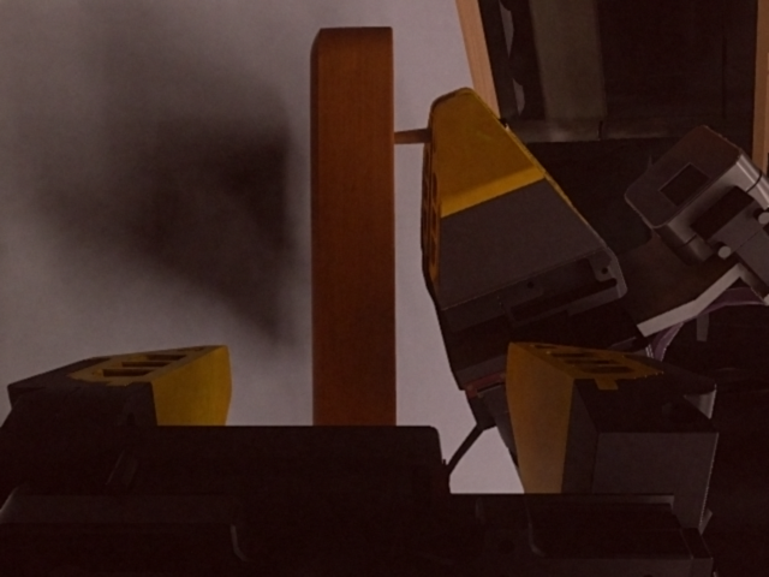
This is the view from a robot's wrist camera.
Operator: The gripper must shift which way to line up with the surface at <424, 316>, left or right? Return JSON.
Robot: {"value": "right"}
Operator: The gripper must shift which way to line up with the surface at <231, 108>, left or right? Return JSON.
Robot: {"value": "left"}
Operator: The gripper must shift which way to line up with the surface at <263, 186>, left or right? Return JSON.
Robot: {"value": "left"}
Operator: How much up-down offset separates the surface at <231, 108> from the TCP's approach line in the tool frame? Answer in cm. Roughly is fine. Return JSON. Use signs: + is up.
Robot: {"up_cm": 4}
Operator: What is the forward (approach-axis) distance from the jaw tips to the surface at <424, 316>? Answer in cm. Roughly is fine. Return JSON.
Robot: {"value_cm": 29}
